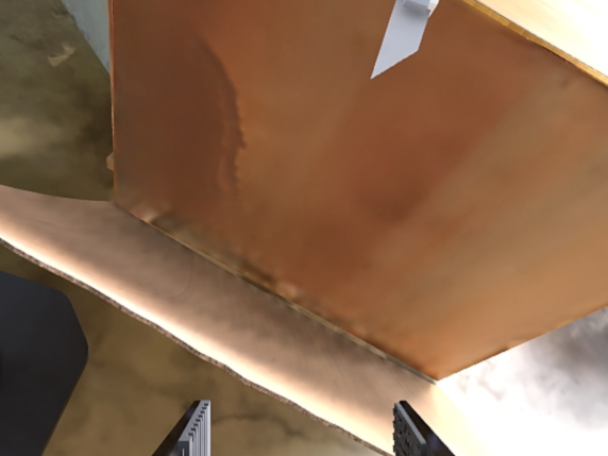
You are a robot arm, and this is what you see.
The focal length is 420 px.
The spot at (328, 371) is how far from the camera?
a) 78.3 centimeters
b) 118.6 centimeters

a

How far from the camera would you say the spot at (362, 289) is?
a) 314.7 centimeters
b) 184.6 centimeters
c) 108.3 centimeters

c

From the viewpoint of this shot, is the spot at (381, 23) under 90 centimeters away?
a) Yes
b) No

a

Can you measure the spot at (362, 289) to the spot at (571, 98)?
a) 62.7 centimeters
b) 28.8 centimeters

a

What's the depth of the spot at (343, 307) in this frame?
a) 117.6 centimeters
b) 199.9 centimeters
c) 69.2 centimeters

a

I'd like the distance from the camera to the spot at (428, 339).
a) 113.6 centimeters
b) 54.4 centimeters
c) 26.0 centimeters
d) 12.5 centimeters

a

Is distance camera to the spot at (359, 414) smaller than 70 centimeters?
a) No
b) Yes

b

